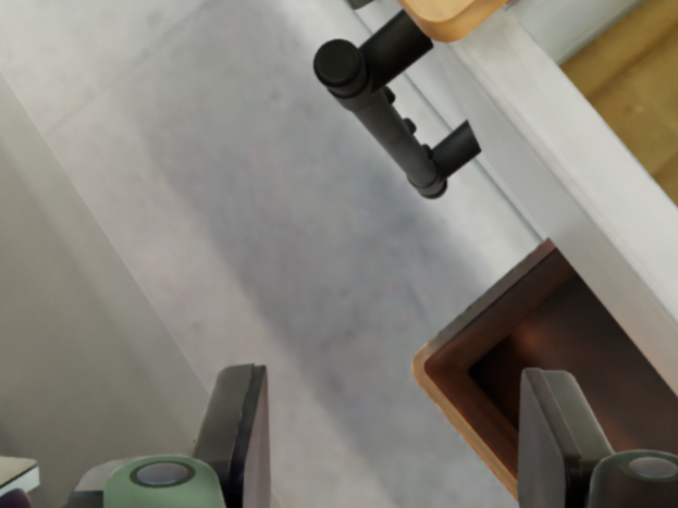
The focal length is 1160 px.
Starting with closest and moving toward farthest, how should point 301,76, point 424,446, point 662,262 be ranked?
point 662,262
point 424,446
point 301,76

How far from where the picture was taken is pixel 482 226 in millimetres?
764

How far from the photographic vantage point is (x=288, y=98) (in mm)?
805

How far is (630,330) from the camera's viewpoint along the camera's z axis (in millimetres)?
310

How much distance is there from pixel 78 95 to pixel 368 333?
27.4cm

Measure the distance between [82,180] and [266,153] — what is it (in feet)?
0.45

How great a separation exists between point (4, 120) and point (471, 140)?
0.45m

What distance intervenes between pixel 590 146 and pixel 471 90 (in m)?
0.04

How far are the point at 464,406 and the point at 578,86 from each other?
0.20m

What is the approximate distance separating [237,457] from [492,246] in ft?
2.10

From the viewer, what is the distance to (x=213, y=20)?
824 millimetres

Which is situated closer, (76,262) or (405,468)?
(405,468)

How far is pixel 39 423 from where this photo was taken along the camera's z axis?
0.82 meters

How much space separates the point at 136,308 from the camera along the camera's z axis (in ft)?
2.66

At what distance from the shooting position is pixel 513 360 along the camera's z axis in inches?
21.28

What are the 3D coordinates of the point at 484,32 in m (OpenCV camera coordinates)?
(0.026, -0.040, 0.206)

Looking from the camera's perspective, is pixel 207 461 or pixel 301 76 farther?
pixel 301 76

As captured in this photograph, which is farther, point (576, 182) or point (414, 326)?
point (414, 326)

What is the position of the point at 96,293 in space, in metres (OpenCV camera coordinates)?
(-0.171, 0.028, 0.820)

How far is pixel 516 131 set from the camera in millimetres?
209

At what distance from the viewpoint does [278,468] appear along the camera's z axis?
30.55 inches

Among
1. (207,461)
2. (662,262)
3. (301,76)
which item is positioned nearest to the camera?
(207,461)

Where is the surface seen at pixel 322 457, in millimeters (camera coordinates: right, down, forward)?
(-11, 135, 770)
